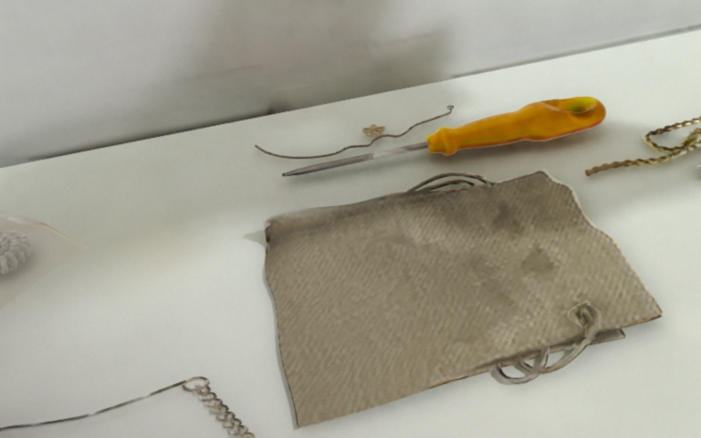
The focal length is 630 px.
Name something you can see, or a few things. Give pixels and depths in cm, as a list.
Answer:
- silver chain necklace (214,405): 19.6 cm
- gold rope chain (594,170): 28.2 cm
- beige fabric pouch (390,304): 22.3 cm
- yellow handled screwdriver (582,110): 31.4 cm
- small gold jewelry (372,130): 33.2 cm

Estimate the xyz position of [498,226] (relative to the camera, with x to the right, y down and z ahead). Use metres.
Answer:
(0.060, 0.003, 0.255)

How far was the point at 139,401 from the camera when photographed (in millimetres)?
201

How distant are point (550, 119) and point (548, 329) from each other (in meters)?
0.128

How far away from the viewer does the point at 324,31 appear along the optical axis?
349mm

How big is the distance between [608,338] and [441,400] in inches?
2.32

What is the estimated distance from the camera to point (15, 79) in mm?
321

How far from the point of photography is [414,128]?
33.7 cm

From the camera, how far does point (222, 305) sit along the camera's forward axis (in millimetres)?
235

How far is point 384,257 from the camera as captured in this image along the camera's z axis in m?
0.245

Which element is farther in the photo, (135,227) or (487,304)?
(135,227)

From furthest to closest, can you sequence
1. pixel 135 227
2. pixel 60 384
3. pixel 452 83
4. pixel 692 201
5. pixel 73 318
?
pixel 452 83 → pixel 135 227 → pixel 692 201 → pixel 73 318 → pixel 60 384

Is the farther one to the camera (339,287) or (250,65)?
(250,65)

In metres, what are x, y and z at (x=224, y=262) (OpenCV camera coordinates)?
(-0.051, 0.018, 0.256)

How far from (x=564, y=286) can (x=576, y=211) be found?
4.7cm

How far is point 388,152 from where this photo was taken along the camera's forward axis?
0.997 feet

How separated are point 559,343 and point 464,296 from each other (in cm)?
3.7

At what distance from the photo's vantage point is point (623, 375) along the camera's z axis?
0.193 metres
